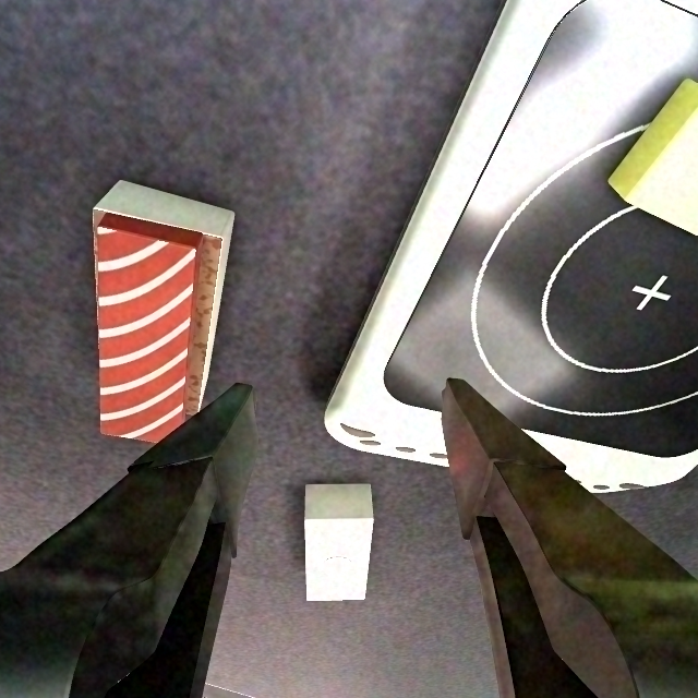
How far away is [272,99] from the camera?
157 millimetres

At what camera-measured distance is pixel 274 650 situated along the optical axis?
0.38 meters

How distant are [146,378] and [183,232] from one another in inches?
1.98

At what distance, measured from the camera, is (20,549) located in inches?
11.50

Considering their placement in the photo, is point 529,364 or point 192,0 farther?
point 529,364

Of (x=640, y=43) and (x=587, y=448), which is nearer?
(x=640, y=43)

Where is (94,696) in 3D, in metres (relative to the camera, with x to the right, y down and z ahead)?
(-0.028, 0.038, 0.063)

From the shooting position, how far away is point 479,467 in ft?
0.34

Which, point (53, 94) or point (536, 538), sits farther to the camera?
point (53, 94)

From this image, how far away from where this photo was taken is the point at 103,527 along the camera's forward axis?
0.08 metres

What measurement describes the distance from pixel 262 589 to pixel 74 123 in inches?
10.41

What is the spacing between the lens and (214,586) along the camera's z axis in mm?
103

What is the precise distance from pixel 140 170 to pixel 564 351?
0.457 ft

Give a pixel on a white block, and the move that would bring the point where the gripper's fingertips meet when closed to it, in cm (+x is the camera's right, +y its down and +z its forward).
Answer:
(337, 550), offset (-0.6, 8.5, 13.4)

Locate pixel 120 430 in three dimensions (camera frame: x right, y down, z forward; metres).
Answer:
(-0.076, 0.027, 0.190)

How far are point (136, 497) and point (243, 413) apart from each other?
3.1 cm

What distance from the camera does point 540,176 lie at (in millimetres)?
140

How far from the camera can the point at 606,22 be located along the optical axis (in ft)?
0.39
